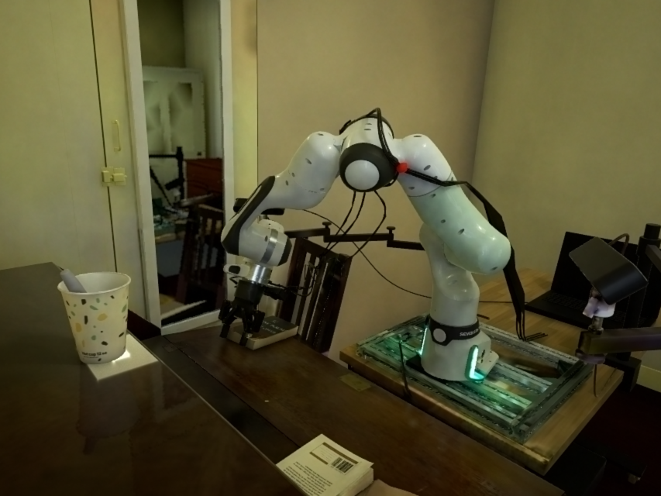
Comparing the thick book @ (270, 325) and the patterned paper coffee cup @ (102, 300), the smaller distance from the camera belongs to the patterned paper coffee cup.
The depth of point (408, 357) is 50.5 inches.
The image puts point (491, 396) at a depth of 43.0 inches.
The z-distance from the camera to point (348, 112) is 85.6 inches.
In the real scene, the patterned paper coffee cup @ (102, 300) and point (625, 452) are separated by 93.3 inches, point to point.
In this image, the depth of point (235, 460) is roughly 18.1 inches.
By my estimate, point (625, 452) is 81.1 inches from the camera.
